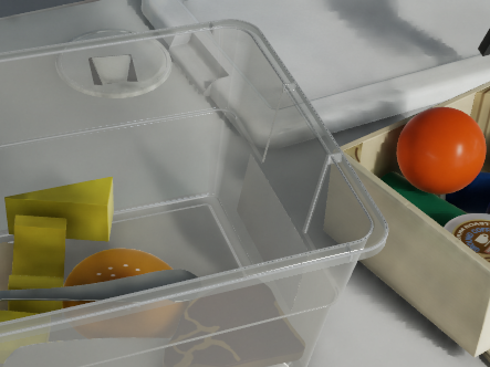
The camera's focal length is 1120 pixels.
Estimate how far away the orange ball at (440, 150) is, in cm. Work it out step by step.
Real size: about 5.1 cm
Opposite edges: (397, 150), (485, 150)
Size in pixels = 485 - 397 = 88 px
Depth = focal length * real size / size in pixels = 1120 * 5.1 / 88 = 64.9 cm
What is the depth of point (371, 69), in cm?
80.0
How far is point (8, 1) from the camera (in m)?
0.826
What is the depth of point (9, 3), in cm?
82.8
